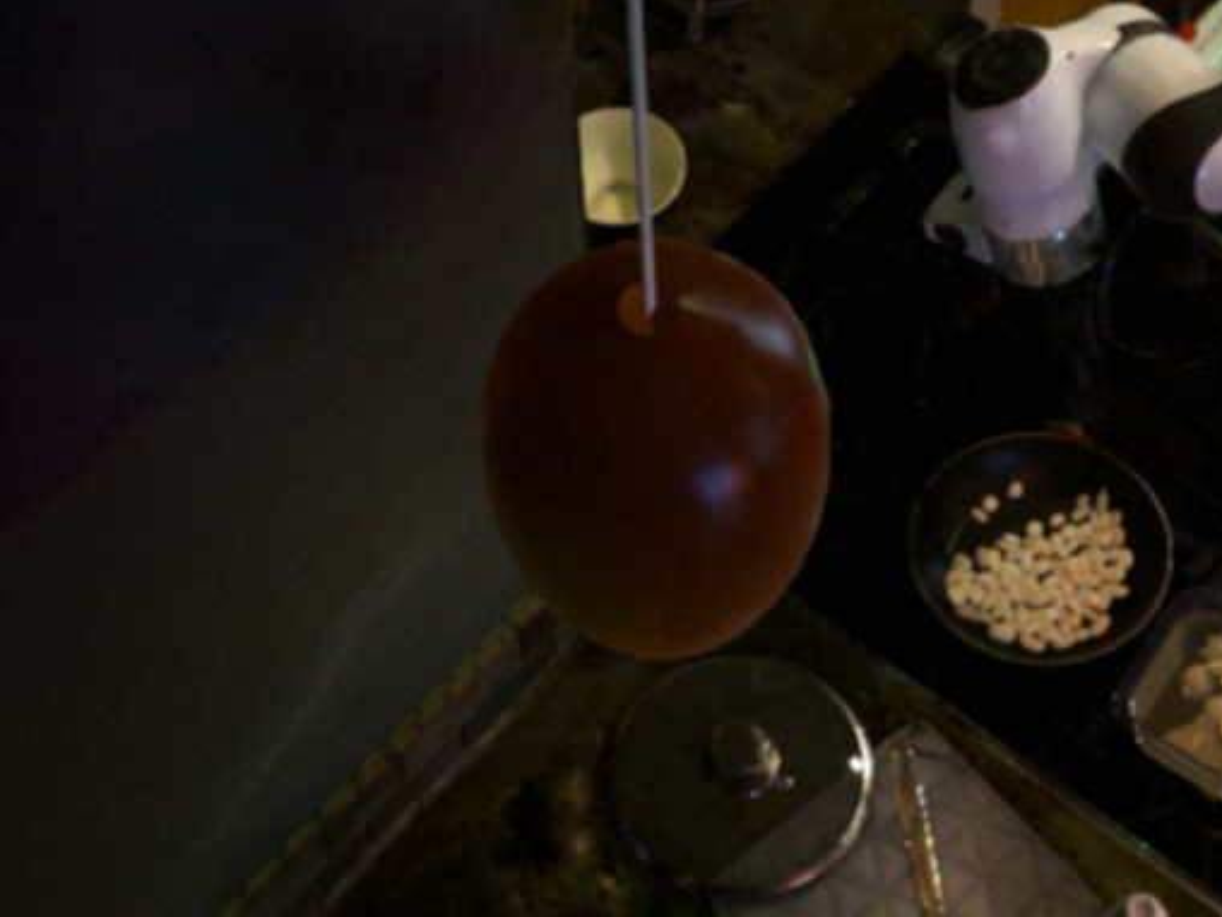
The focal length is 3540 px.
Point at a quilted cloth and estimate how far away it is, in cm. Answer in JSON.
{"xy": [997, 838], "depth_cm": 248.3}
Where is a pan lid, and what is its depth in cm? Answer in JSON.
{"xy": [770, 756], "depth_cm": 248.8}
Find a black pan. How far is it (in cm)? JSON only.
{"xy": [1042, 463], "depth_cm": 276.0}
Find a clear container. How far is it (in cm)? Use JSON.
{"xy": [1167, 651], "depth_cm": 265.1}
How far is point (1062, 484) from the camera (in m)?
2.761
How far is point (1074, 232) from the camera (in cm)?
245.0
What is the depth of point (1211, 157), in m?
2.351
